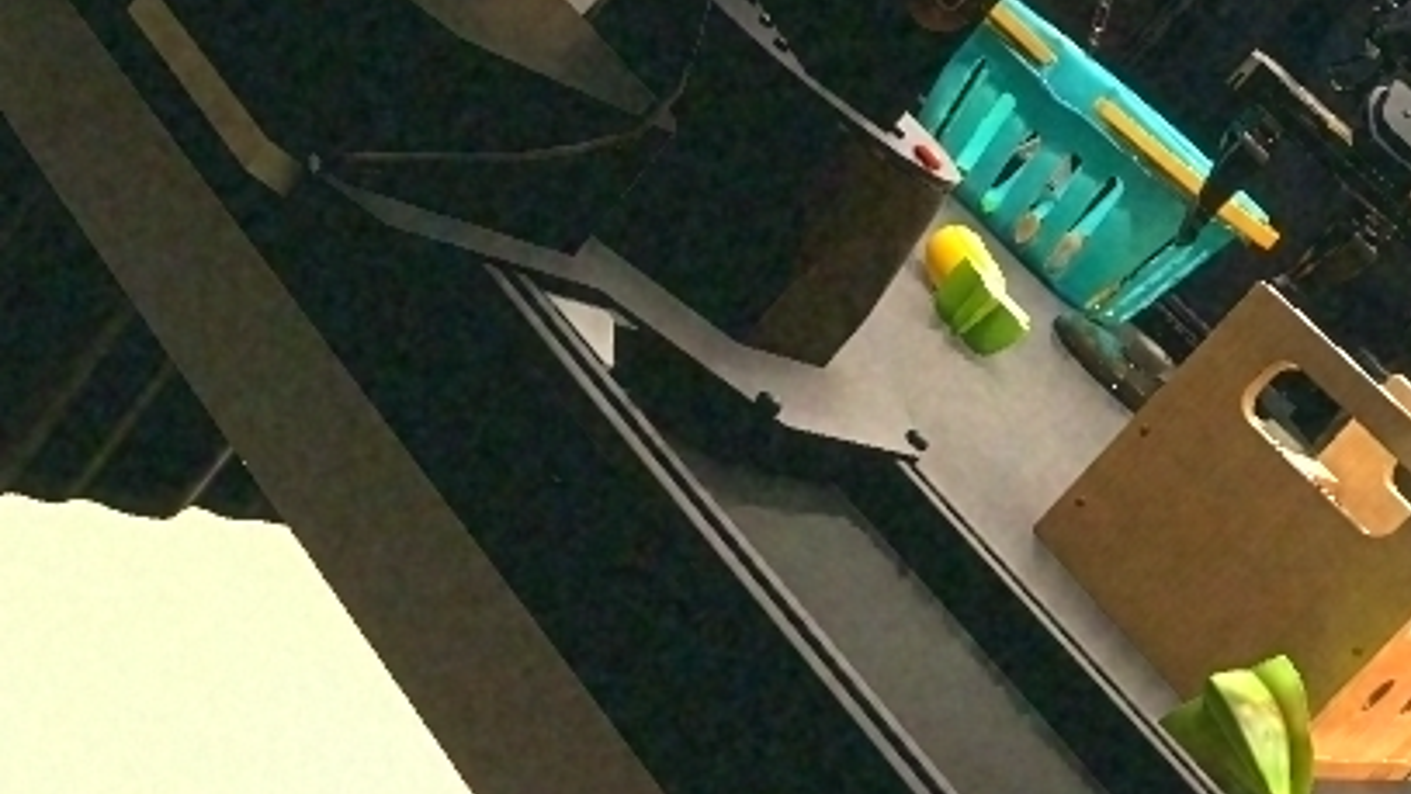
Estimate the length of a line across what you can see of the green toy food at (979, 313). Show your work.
Real size ≈ 4.6 cm
Opposite edges: (946, 280), (1012, 346)
Apparent size = √((1012 − 946)² + (346 − 280)²) = 93 px
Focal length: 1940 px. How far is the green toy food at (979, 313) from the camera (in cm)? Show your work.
Depth = focal length × real size / apparent size = 1940 × 4.6 / 93 = 96.0 cm
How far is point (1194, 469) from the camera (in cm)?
70.7
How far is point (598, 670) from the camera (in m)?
0.447
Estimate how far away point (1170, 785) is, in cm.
55.0
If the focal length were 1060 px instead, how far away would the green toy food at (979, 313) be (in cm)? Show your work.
Depth = focal length × real size / apparent size = 1060 × 4.6 / 93 = 52.4 cm
